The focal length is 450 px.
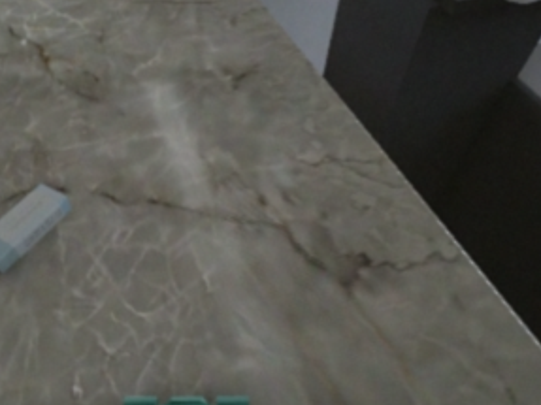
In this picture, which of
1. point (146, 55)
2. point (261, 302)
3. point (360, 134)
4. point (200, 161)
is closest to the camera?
point (261, 302)

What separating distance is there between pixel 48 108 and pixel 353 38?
1.127ft

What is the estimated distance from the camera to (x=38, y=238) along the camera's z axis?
0.715 ft

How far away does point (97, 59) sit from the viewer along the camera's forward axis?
0.325 metres

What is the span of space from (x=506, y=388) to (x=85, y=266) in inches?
7.70

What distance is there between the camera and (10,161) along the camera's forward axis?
0.254 meters

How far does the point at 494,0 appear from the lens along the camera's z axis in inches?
16.00

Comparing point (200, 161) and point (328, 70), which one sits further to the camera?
point (328, 70)

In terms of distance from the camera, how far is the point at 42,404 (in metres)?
0.167

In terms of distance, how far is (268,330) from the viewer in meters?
0.199

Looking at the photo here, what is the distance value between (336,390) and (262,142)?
0.153 metres

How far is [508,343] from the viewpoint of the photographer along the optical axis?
0.208 metres

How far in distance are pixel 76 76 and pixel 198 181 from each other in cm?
13.2

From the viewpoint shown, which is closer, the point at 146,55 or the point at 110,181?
the point at 110,181

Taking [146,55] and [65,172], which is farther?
[146,55]

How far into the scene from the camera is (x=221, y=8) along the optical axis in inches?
15.02

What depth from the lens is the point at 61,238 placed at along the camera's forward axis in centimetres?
22.1

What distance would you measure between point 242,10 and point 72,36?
13.3cm

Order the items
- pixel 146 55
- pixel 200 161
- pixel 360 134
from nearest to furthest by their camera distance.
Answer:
pixel 200 161 → pixel 360 134 → pixel 146 55

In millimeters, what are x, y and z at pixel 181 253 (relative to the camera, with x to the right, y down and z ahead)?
(-45, 26, 223)

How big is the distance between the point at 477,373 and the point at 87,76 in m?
0.291

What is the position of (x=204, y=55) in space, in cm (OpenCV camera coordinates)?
(-4.9, -10.4, 33.7)

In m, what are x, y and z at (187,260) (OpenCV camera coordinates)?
(-0.042, 0.029, 0.220)
